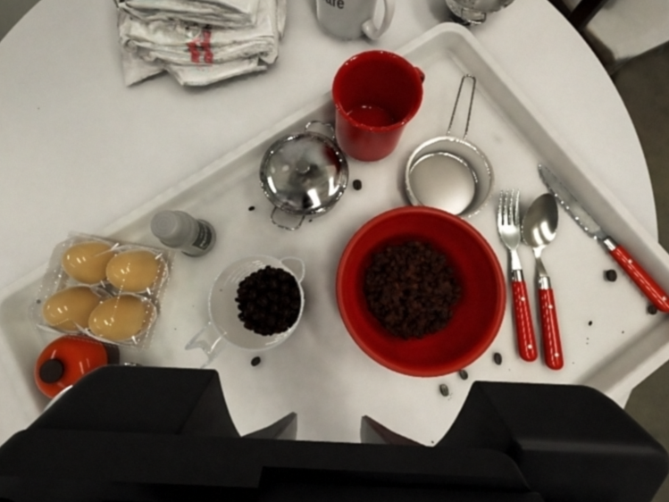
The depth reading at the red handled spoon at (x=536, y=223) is 34.8 centimetres.
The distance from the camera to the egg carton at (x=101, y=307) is 25.9 centimetres.
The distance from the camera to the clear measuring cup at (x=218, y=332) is 24.5 centimetres.
